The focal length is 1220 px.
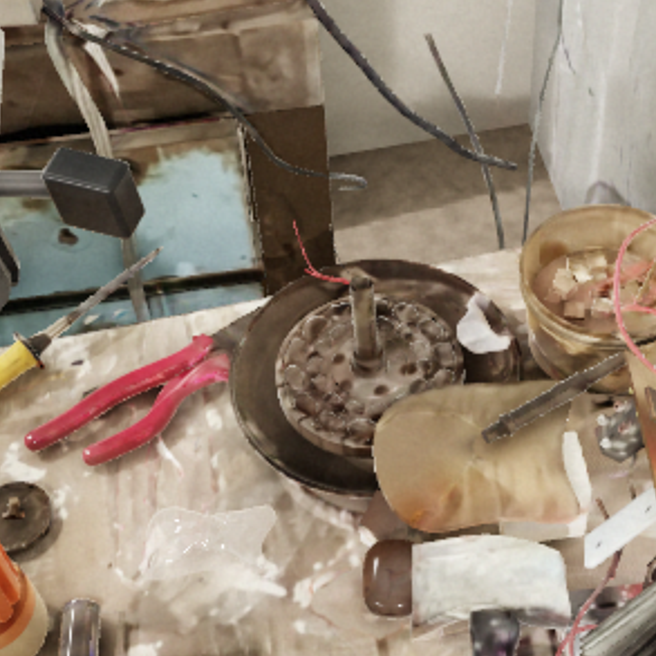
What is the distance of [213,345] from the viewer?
2.840 feet

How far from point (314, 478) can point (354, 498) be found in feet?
0.114

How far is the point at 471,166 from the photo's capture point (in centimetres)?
209.2

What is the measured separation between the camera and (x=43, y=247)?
982 millimetres

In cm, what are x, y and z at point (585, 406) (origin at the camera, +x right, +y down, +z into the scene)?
(17.6, 5.3, 82.4)

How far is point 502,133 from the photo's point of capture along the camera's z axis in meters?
2.138

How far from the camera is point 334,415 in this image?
77.9 centimetres

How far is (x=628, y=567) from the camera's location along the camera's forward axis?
747 millimetres

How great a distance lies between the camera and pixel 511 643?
671mm

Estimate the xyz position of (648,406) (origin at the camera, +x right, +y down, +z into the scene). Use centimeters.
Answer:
(17.8, 4.4, 67.1)

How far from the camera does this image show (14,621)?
0.710m
